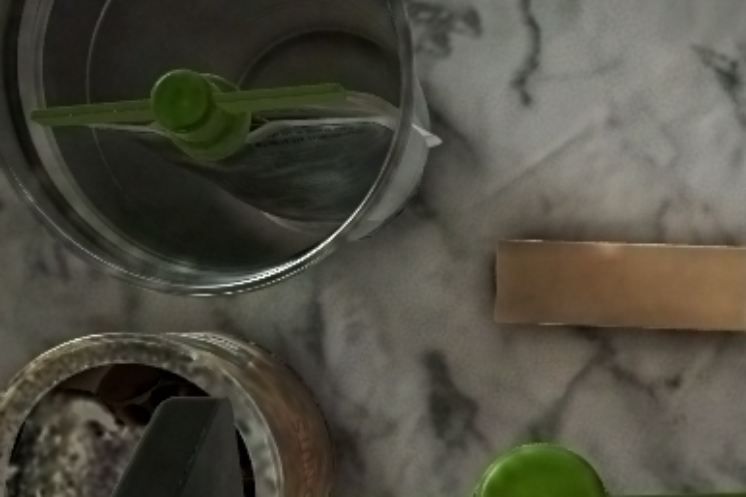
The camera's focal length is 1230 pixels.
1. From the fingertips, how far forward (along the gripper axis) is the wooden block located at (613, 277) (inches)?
Around 8.6 in to go.
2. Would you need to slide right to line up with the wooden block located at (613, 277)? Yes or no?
yes
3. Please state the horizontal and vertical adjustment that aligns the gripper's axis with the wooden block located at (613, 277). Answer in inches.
Move the gripper 0.9 in right and 3.2 in down.
